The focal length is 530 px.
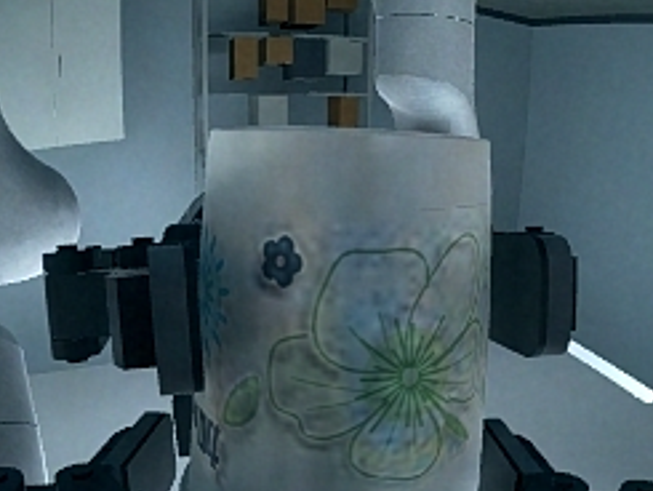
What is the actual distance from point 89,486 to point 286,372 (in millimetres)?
50

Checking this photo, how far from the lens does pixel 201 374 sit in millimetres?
72

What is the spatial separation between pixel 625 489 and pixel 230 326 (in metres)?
0.086

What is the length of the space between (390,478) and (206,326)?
0.041 m

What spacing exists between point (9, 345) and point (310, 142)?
15.63 inches

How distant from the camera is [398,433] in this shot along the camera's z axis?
82 mm

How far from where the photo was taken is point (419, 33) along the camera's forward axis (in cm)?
51.9

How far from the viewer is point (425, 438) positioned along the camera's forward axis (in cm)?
8.4

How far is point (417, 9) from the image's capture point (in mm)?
513

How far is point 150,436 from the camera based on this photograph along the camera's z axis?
0.120 m

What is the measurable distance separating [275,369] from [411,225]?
3.0 centimetres

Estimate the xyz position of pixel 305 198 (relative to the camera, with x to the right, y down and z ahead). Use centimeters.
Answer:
(-0.3, -0.7, 7.6)

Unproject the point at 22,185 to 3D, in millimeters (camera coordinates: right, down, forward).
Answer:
(-259, -60, 408)

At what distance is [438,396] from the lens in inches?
3.30

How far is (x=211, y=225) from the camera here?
8.8 cm

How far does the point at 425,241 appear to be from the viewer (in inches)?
3.08

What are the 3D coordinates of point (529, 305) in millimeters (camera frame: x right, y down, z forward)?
(36, 10, 90)
